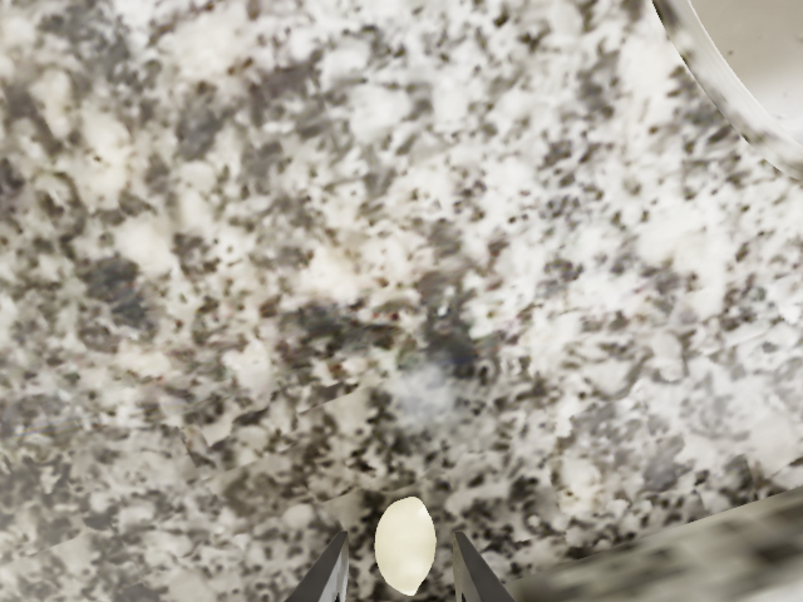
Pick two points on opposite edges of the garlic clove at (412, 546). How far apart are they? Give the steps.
Actual span ≈ 1.8 cm
Edges: (375, 546), (435, 546)
Apparent span = 435 − 375 = 60 px
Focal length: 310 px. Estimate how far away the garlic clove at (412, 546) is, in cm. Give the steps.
Distance = focal length × actual span ÷ apparent span = 310 × 1.8 ÷ 60 = 9.3 cm
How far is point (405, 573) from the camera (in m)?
0.09
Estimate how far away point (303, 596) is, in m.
0.07
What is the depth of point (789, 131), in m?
0.19
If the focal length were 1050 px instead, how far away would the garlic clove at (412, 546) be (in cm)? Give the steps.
Distance = focal length × actual span ÷ apparent span = 1050 × 1.8 ÷ 60 = 31.5 cm
